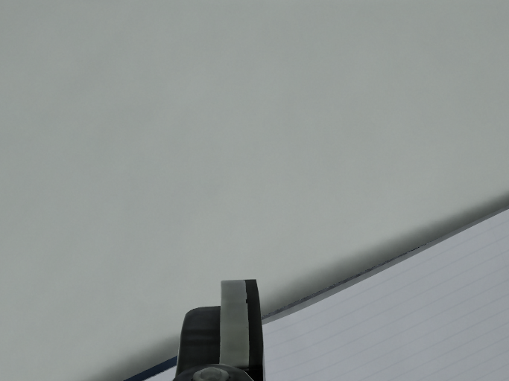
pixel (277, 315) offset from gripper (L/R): left by 0.5 cm
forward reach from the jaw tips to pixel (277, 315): 26.5 cm
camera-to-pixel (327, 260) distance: 45.9 cm
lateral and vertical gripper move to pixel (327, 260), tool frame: right by 2.2 cm; down by 9.4 cm
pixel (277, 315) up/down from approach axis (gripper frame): down by 12.2 cm
